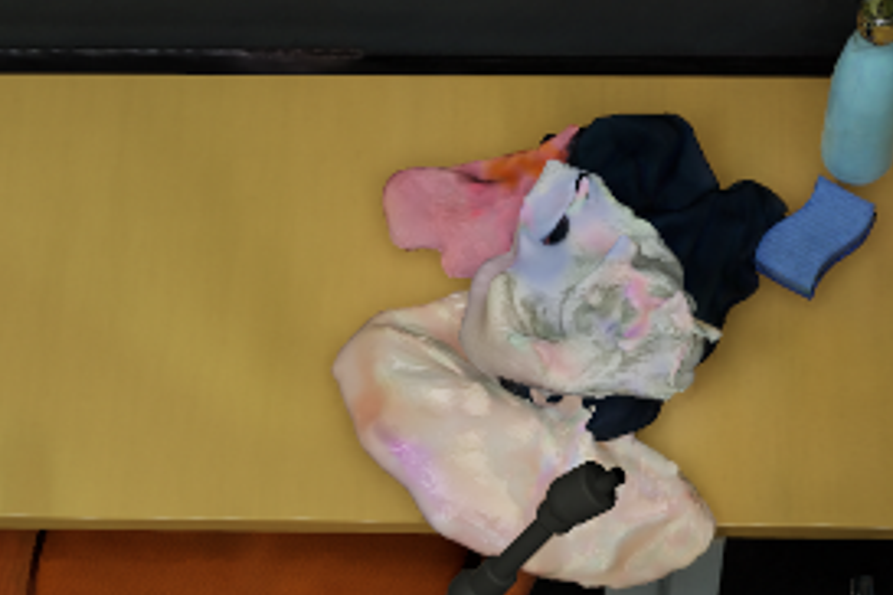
In reality, the blue sponge at (825, 230) is 6 centimeters wide.
From the crumpled whitish cloth at (590, 325) to the blue sponge at (825, 230) it is 26 centimeters.
